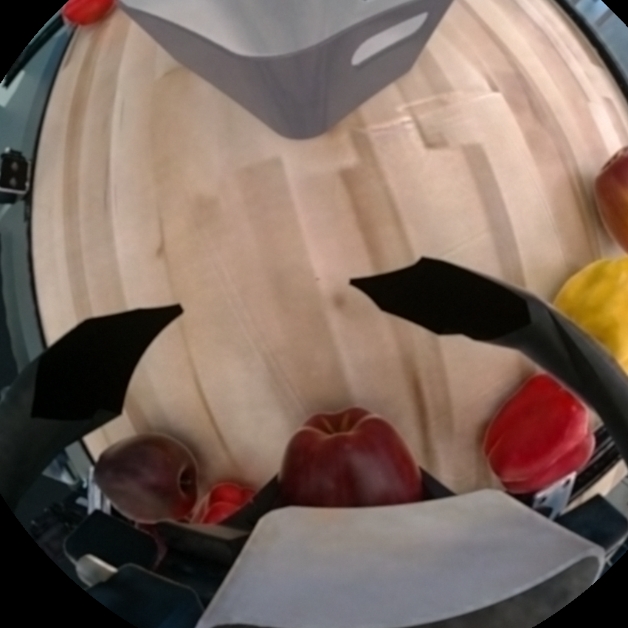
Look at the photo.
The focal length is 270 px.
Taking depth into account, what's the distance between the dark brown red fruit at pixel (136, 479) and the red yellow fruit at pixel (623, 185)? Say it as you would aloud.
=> thirty-six centimetres
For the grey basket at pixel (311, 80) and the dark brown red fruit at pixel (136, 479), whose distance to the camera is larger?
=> the dark brown red fruit
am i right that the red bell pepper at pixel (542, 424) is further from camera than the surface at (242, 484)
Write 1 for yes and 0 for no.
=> 0
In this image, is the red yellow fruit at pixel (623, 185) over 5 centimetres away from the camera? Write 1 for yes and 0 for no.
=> 1
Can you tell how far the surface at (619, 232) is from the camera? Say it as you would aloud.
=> ten centimetres
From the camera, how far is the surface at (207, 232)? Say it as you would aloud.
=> fifteen centimetres
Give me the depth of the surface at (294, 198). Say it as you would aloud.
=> fourteen centimetres
